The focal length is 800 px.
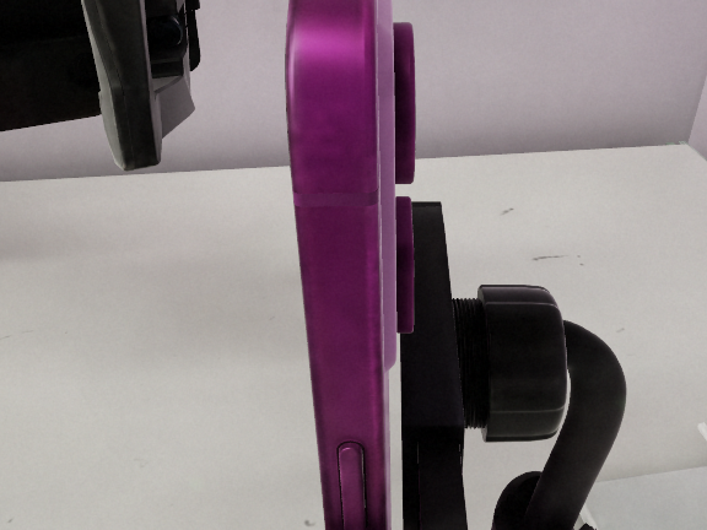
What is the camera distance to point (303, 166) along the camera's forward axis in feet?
0.223

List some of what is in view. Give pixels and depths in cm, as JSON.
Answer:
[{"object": "purple phone", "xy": [357, 241], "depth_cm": 7.2}]

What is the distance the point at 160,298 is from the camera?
0.484 m

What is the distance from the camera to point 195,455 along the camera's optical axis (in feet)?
1.252

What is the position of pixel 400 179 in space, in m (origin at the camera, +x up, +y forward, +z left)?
(0.008, 0.078, -0.005)

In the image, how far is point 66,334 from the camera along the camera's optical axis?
17.92 inches

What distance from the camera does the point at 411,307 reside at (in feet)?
0.284

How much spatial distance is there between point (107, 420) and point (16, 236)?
19.6cm

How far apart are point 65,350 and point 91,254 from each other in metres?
0.096

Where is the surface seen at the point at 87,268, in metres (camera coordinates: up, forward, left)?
(-0.002, 0.510, 0.166)

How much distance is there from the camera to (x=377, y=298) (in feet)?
0.251

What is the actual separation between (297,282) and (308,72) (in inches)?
17.19

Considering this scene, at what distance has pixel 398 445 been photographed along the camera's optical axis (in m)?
0.389

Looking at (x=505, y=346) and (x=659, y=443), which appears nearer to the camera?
(x=505, y=346)

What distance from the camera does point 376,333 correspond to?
0.079m

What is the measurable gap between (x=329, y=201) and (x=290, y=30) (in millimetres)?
15

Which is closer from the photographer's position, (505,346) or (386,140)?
(386,140)

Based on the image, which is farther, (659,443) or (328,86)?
(659,443)
